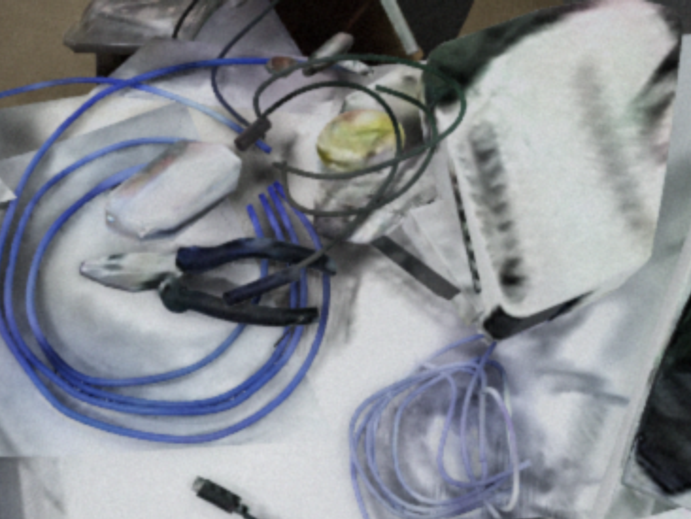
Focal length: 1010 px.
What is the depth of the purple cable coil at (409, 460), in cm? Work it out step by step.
Real size ≈ 10.5 cm
Edges: (353, 486), (511, 415)
Size in pixels = √((511 − 353)² + (486 − 415)²) = 173 px
Depth = focal length × real size ÷ size in pixels = 1010 × 10.5 ÷ 173 = 61.3 cm
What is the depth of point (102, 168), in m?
0.700
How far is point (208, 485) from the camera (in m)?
0.611
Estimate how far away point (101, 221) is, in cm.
68.3
